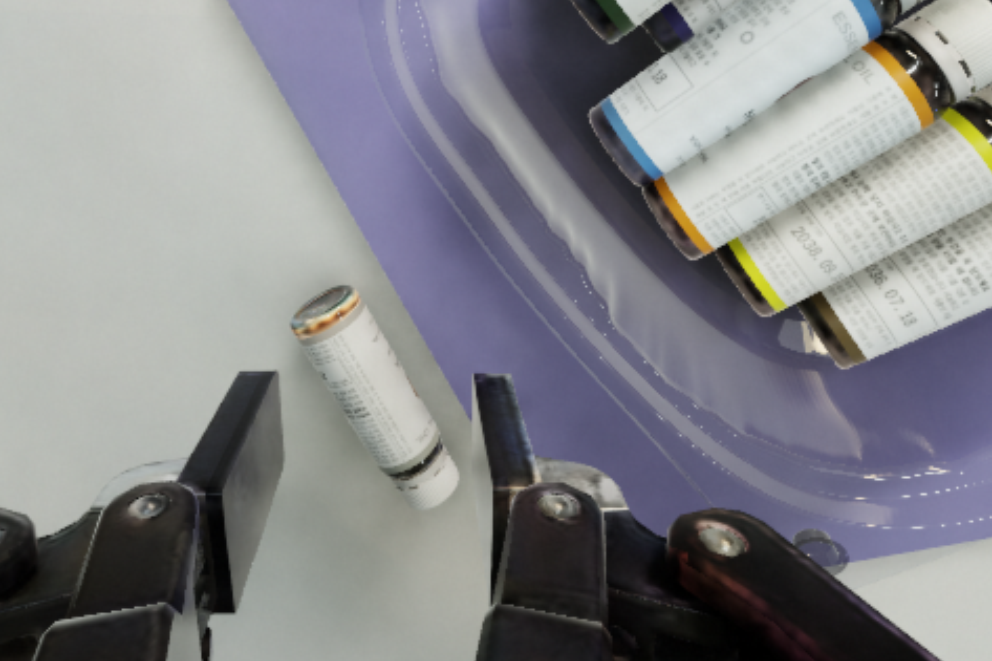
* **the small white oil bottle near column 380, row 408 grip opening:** 23 mm
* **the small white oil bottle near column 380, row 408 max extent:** 66 mm
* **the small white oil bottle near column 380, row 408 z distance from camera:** 213 mm
